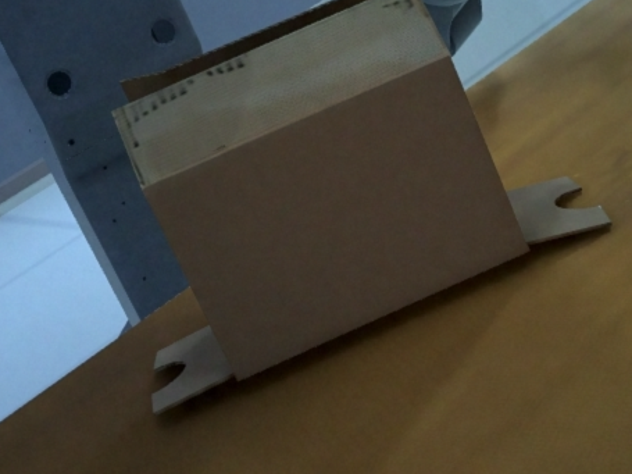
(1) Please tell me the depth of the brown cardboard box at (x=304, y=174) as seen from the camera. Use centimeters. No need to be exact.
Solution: 81 centimetres
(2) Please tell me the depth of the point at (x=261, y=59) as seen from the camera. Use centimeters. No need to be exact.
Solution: 82 centimetres
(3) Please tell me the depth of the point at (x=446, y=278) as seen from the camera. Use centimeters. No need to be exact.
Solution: 85 centimetres
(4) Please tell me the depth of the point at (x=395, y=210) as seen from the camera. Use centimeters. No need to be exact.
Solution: 83 centimetres
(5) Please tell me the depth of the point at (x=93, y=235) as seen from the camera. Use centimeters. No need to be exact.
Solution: 151 centimetres
